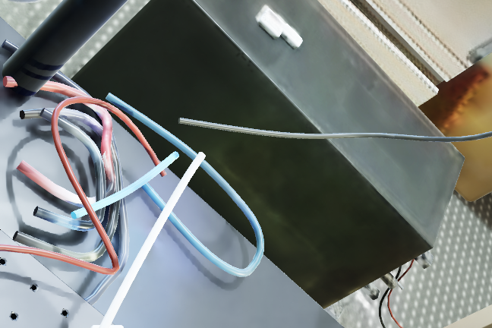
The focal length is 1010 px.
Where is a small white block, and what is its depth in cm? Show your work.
Pixel: (291, 37)
Edge pixels: (261, 15), (299, 46)
Apparent span = sqrt((299 - 261)^2 + (46 - 15)^2) = 49 px
Physical span: about 7.2 cm
Depth = focal length * physical span / apparent span = 1010 * 7.2 / 49 = 148.4 cm
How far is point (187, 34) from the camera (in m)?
1.41
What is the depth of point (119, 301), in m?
0.57
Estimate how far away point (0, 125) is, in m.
0.69
